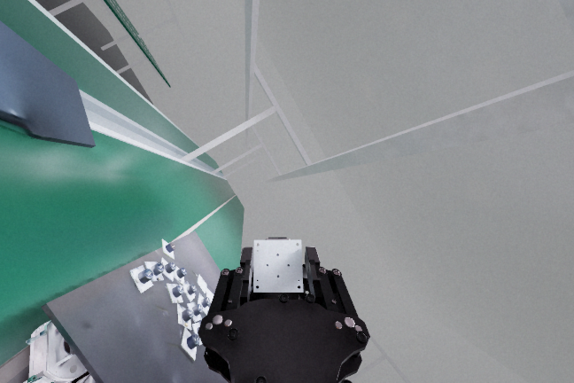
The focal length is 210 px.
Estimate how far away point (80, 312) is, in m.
0.241
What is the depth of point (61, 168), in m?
0.430
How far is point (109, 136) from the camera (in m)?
0.699
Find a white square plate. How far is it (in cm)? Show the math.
Pixel: (274, 268)
Endpoints: (278, 240), (278, 292)
Size in the image = 292 − 240 = 52 px
Physical size ≈ 4.2 cm
Distance = focal length × physical size / size in the image = 210 × 4.2 / 52 = 17.0 cm
